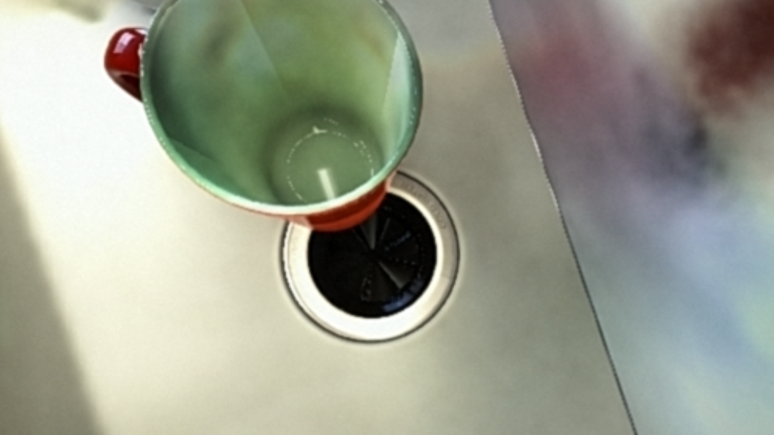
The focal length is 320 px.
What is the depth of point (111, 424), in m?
0.185
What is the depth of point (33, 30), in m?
0.191
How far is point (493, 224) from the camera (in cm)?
22.3
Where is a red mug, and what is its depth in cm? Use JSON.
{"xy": [330, 93], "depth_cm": 18.3}
